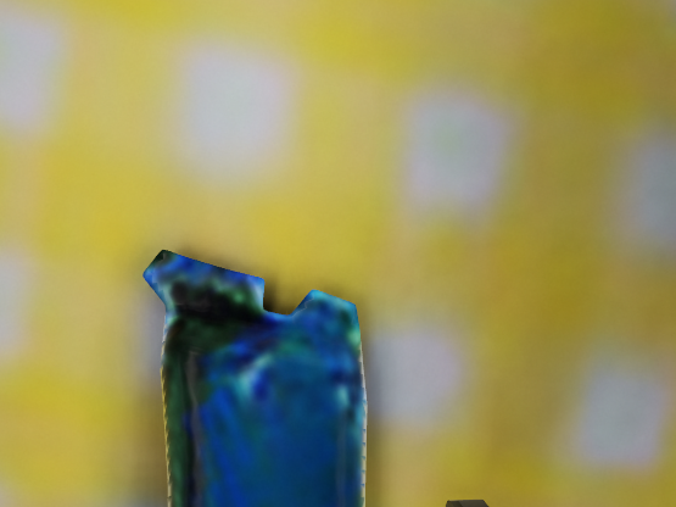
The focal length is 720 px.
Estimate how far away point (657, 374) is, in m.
0.175
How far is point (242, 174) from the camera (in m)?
0.168
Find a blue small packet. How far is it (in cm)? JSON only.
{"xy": [250, 427], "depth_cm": 15.3}
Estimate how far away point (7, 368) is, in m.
0.171
